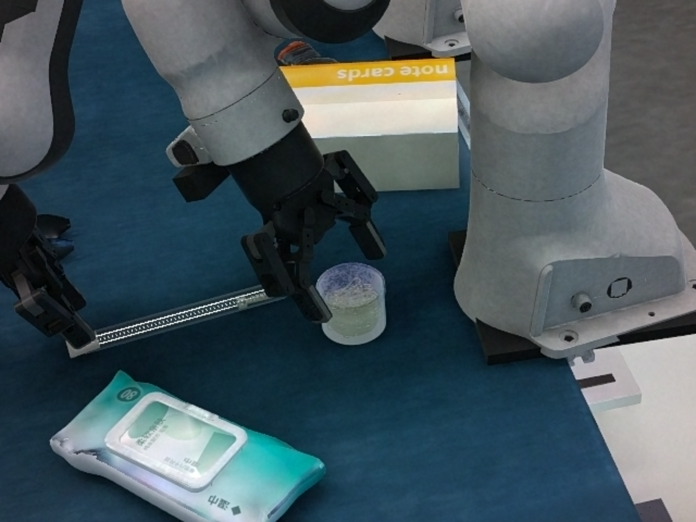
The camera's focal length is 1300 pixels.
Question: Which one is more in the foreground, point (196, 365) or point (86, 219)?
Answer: point (196, 365)

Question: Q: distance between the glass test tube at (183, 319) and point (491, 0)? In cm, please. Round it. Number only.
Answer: 45

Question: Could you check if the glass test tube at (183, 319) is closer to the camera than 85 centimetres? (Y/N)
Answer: N

